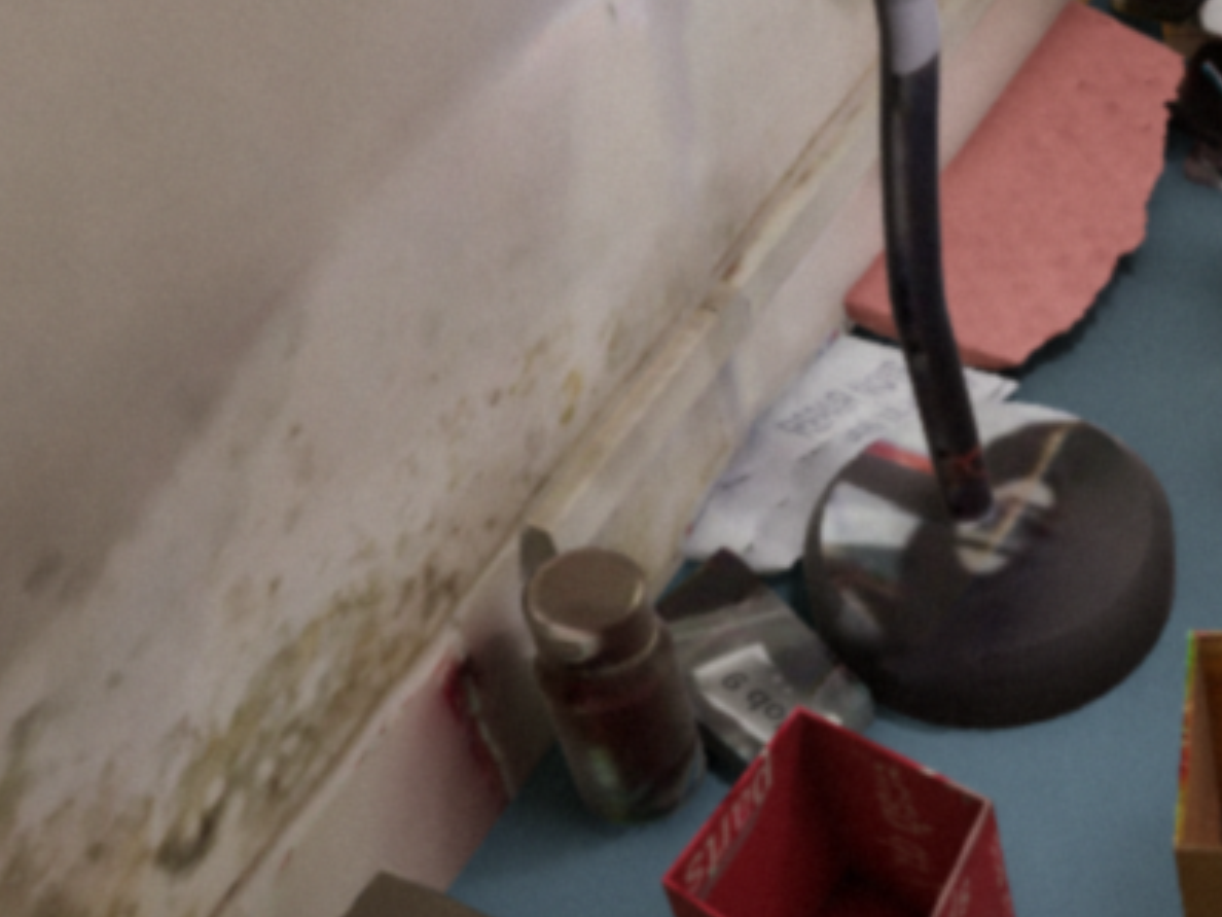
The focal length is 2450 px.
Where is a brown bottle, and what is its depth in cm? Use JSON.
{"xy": [624, 736], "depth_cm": 101.6}
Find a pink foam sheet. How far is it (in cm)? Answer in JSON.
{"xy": [1029, 273], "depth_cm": 123.9}
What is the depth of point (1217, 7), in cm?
135.9
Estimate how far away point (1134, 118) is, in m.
1.31
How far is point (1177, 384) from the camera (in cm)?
121.3
